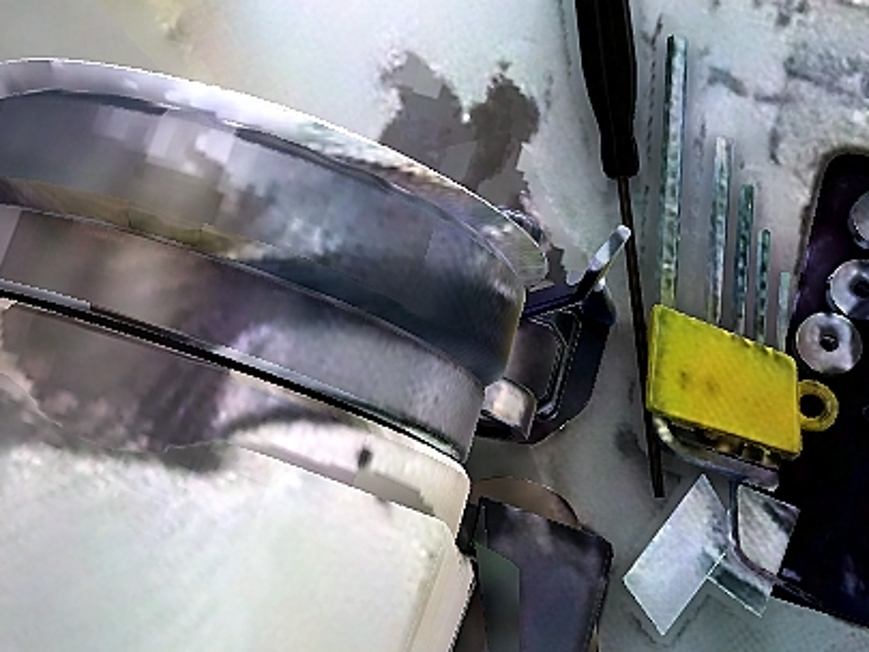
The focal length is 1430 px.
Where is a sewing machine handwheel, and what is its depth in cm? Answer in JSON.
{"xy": [440, 288], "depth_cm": 27.0}
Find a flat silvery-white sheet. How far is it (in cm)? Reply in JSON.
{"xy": [704, 550], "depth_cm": 47.5}
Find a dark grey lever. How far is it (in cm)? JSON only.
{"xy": [558, 616], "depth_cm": 41.2}
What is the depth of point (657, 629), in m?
0.47
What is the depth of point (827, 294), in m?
0.51
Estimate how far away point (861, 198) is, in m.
0.51
